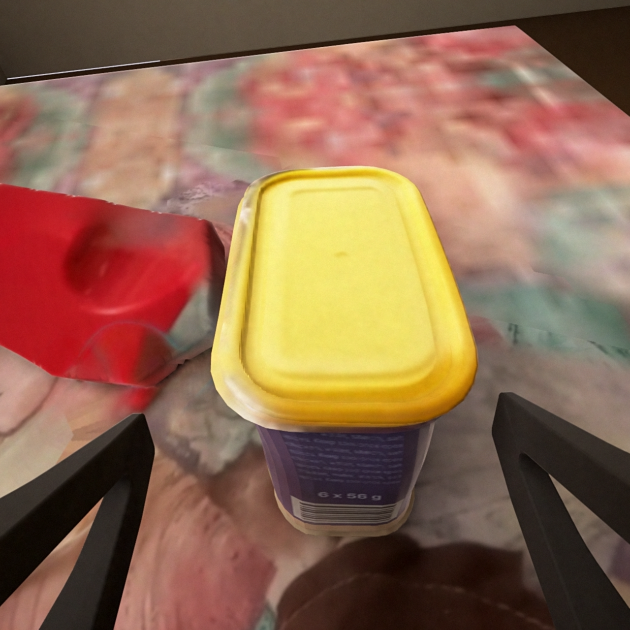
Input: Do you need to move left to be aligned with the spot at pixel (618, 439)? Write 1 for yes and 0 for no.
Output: 0
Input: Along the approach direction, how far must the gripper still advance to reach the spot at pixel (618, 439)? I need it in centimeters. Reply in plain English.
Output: Only counting the approach direction, the spot at pixel (618, 439) is forward of the fingertip plane by 5.0 cm.
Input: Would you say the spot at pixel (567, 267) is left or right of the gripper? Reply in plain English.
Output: The spot at pixel (567, 267) lies to the gripper's right.
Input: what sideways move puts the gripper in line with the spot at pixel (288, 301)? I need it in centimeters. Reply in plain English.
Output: Seen from the wrist camera, the spot at pixel (288, 301) is offset from the fingertips by 0.8 cm left.
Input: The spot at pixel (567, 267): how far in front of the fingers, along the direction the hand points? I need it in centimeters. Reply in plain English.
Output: Along where the gripper points, the separation between its tips and the spot at pixel (567, 267) is 14.4 cm.
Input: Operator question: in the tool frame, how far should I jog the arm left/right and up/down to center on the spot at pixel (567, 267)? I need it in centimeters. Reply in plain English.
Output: In the gripper's frame, pointing the fingers straight at the spot at pixel (567, 267) calls for a shift of 14.4 cm right and 2.2 cm down.
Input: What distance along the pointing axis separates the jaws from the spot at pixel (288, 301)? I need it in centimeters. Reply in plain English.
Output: The forward distance from the fingertips along the gripper's axis to the spot at pixel (288, 301) is 1.9 cm.
